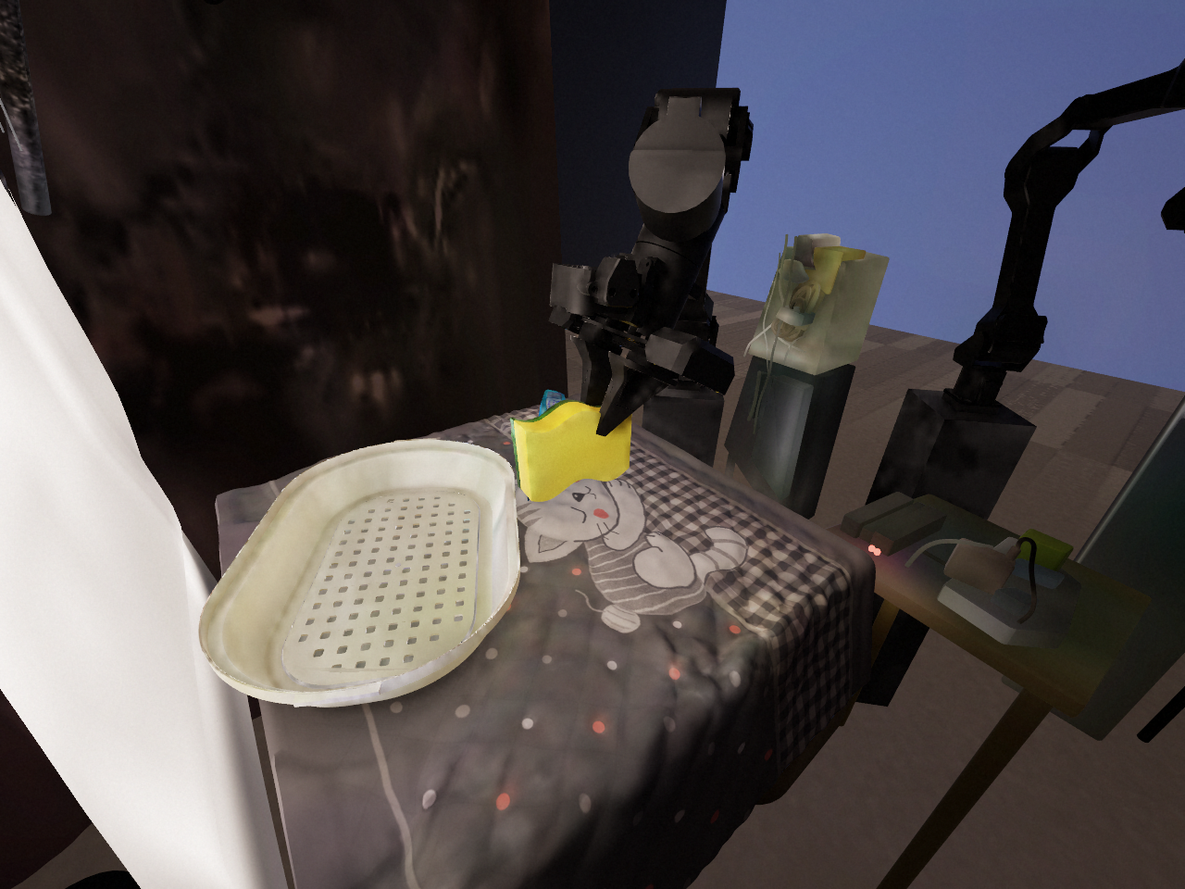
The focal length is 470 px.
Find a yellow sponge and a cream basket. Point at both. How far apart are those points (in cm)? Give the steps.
Yellow sponge: at (561, 448), depth: about 38.5 cm
Cream basket: at (336, 605), depth: about 39.0 cm
Offset in the image plane: about 22.7 cm
Depth offset = 39.0 - 38.5 = 0.5 cm
Total distance = sqrt(offset in the image plane^2 + depth offset^2) = sqrt(22.7^2 + 0.5^2) = 22.7 cm
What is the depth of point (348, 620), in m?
0.374
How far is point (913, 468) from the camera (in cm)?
86.5
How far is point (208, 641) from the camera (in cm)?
31.1
